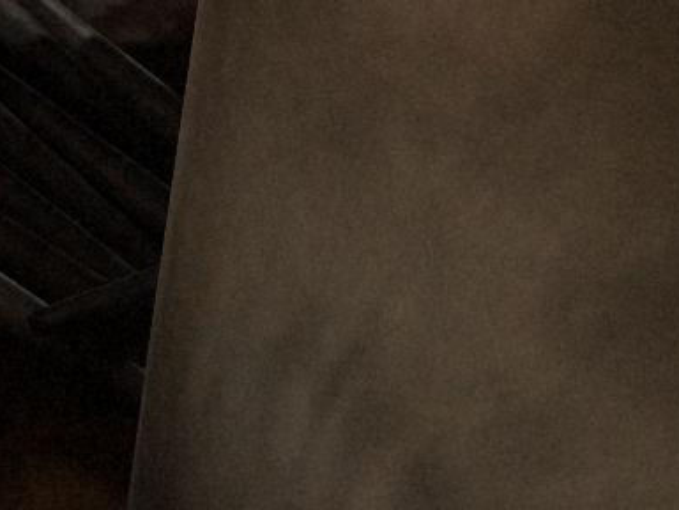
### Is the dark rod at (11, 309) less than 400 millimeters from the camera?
no

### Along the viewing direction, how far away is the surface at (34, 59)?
1088 millimeters

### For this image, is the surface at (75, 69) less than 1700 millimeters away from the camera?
yes

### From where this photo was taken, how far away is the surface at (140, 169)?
1027 millimeters

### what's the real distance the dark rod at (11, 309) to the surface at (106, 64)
146 millimeters

